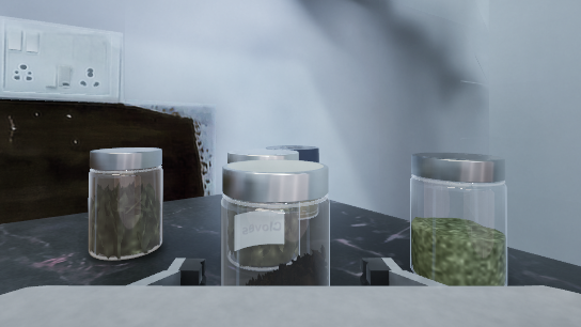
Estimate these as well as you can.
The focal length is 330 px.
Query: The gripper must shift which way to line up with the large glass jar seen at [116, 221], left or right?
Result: Left.
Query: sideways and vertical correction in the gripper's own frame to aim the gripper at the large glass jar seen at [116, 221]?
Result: 169 millimeters to the left / 29 millimeters down.
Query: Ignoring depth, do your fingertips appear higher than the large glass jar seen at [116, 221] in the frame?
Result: No.
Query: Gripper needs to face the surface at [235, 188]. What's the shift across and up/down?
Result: 29 millimeters to the left / 32 millimeters up.
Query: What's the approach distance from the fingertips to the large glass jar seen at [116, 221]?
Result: 184 millimeters.
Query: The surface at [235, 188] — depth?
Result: 217 millimeters.
